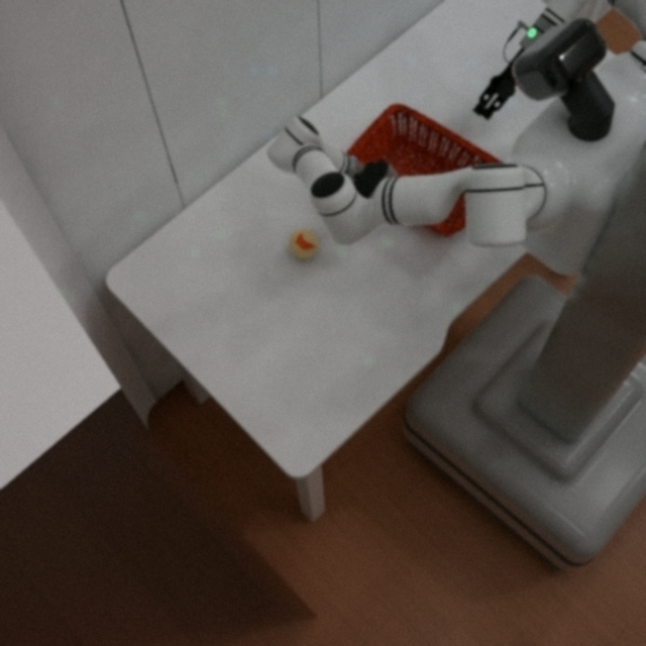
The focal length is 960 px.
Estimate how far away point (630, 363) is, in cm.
171.8
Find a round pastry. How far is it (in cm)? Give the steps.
Pixel: (305, 248)
Edges: (288, 243), (318, 243)
Apparent span = 318 - 288 = 30 px
True span ≈ 5.9 cm
Depth = focal length * true span / apparent span = 960 * 5.9 / 30 = 188.8 cm
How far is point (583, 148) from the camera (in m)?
1.44
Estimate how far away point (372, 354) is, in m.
1.84
